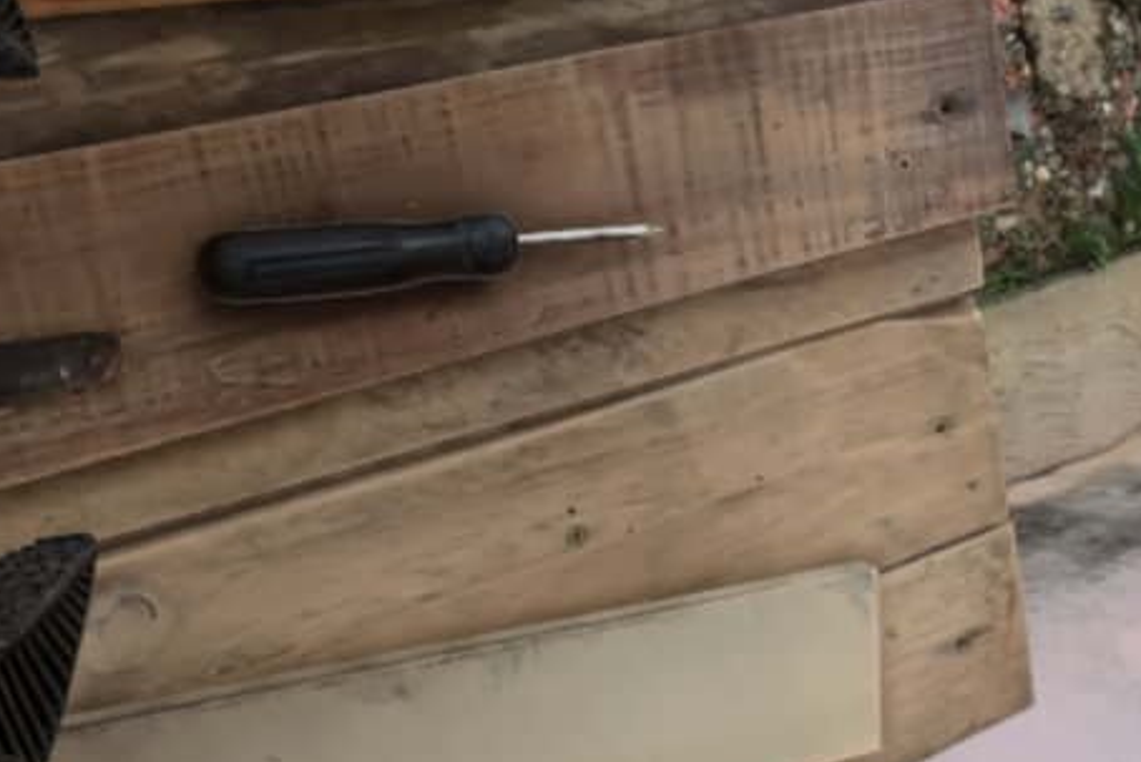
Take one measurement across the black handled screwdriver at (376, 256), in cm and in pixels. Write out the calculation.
Physical size ≈ 13.5 cm
Edges: (194, 269), (645, 237)
Size in the image = √((645 - 194)² + (269 - 237)²) = 452 px
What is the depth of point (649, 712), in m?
0.335
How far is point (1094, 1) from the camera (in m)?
1.532
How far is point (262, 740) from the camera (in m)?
0.287
